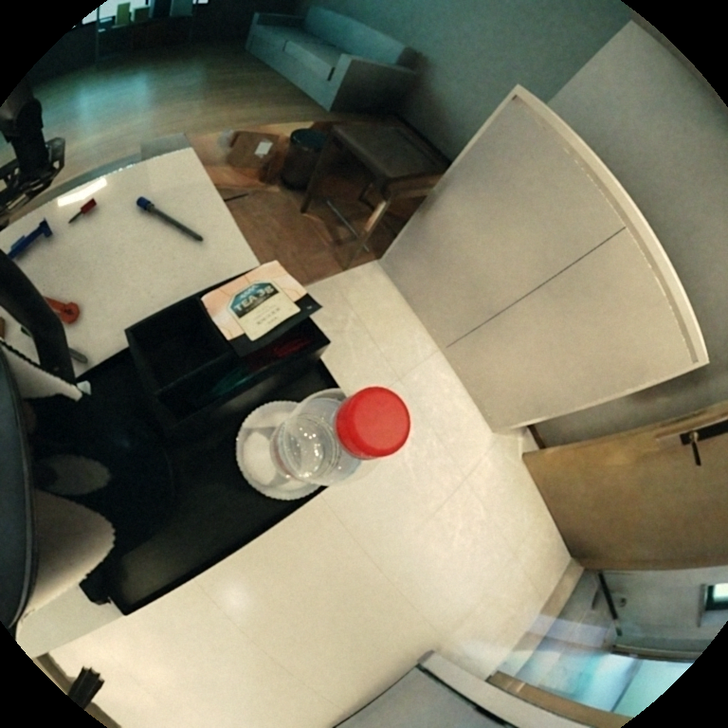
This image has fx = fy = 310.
> Which is at a greater distance from the camera, the clear water bottle located at <315, 450> or the tea bag packet located at <253, 319>?
tea bag packet
> Tell me which of the spot at <146, 554> and the spot at <325, 292> is more distant from the lens.
spot at <325, 292>
> the depth at the carton located at <255, 154>? Report lengths in inches.
55.5
> The spot at <362, 155> closer than the spot at <489, 349>?
Yep.
> checking depth order, the spot at <409, 172> or the spot at <135, 305> nearer the camera?
spot at <135, 305>
